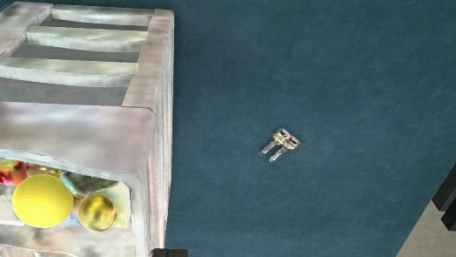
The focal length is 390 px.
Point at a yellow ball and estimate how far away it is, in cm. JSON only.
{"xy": [41, 206], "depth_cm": 21.3}
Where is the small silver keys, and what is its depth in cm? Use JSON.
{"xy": [287, 144], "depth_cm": 46.2}
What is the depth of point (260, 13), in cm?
36.8
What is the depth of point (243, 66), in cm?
40.2
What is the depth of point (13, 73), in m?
0.259
